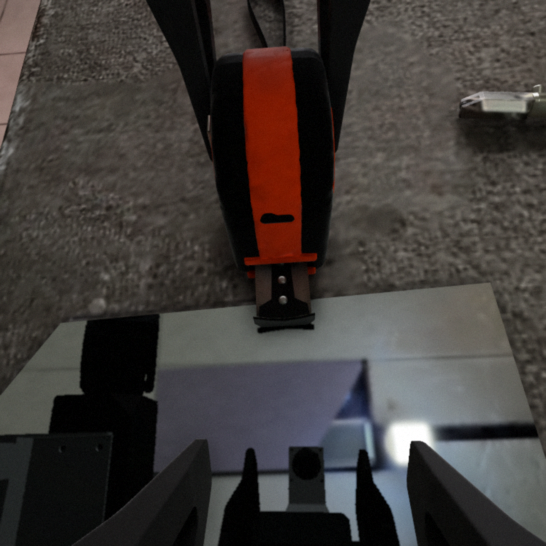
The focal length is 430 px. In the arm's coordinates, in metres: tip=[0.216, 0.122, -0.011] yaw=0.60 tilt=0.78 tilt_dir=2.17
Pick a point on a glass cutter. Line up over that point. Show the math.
Glass cutter: at (533, 109)
Going straight down, the gripper lands at: (306, 459)
Gap right in the picture ≈ 0.106 m
Gap up in the picture ≈ 0.147 m
Picture right, in the arm's axes = (cos(yaw), sin(yaw)) = (cos(0.60), sin(0.60)) = (0.825, 0.565)
Picture up, in the arm's axes = (-sin(yaw), cos(yaw)) = (-0.565, 0.825)
Move = gap right · picture right + gap up · picture up = 0.106 · (0.825, 0.565) + 0.147 · (-0.565, 0.825) = (0.004, 0.181) m
New position = tip + move = (0.216, 0.122) + (0.004, 0.181) = (0.220, 0.303) m
Length of the move = √(0.004² + 0.181²) = 0.181 m
Lined up already (within 0.02 m)? 0.181 ≥ 0.02, so no
